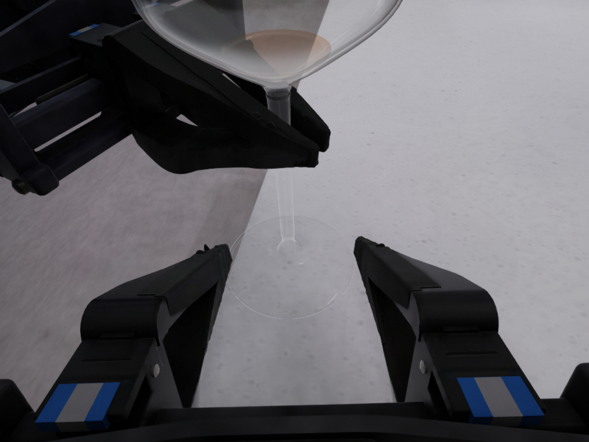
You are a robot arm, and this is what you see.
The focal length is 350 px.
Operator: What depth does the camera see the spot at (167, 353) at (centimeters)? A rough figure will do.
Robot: Maybe 13 cm.
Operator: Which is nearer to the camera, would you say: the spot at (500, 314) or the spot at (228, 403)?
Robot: Closer: the spot at (228, 403)
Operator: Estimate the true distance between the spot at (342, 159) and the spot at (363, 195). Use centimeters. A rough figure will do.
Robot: About 5 cm apart.
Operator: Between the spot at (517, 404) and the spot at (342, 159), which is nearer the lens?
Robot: Pretty sure it's the spot at (517, 404).
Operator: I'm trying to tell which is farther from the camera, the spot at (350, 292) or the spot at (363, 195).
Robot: I think the spot at (363, 195).
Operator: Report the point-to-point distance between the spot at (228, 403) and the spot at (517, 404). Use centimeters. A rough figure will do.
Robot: Just about 13 cm.
